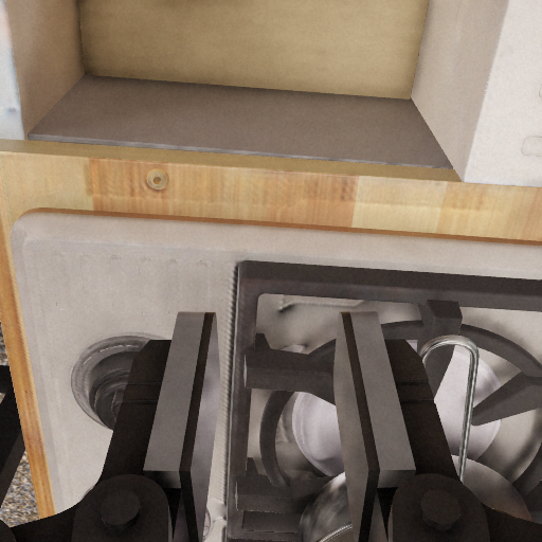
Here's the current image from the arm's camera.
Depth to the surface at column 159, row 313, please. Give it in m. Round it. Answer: 0.22 m, roughly.
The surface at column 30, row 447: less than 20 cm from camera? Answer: No.
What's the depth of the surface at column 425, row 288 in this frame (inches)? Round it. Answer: Somewhere near 8 in.
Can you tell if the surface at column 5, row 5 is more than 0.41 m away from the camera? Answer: No.
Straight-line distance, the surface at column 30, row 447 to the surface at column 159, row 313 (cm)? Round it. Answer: Straight line: 10 cm.
